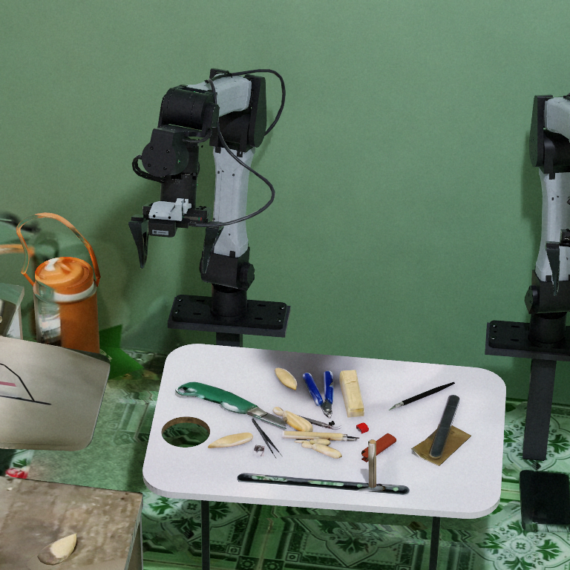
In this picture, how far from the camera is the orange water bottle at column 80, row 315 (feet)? around 12.1 ft
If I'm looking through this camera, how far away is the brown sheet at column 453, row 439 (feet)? around 10.9 ft
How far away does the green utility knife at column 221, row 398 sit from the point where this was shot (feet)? around 11.1 ft
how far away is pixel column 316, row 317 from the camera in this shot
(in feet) around 12.5 ft
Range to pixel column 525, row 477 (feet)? around 11.8 ft
